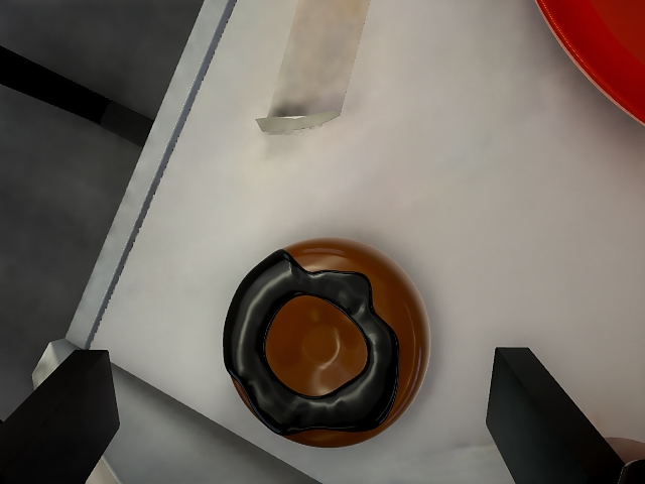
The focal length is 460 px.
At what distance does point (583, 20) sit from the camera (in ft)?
0.436

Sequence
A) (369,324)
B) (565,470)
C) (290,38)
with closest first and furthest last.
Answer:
(565,470)
(369,324)
(290,38)

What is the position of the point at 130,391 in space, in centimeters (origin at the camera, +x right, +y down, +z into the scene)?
(-6.6, 5.1, 15.7)

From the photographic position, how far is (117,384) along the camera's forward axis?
157 mm

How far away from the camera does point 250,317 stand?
12.5 centimetres

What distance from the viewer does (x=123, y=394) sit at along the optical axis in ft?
0.503

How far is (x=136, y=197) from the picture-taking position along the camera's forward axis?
159mm

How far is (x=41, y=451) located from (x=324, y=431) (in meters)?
0.068

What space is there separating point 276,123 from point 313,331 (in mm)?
69

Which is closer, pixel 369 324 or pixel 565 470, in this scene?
pixel 565 470

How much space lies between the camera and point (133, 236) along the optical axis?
0.161m

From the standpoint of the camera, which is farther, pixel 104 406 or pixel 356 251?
pixel 356 251

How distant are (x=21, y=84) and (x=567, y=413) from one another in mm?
1006

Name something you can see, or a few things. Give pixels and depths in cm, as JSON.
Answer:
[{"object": "brown toy donut", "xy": [292, 340], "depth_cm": 12.7}]

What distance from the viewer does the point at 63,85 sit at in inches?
35.97

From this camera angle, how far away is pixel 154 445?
0.139 m

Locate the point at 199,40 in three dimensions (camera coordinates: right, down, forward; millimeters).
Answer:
(-42, -68, 154)

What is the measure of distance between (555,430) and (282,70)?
12.8 cm
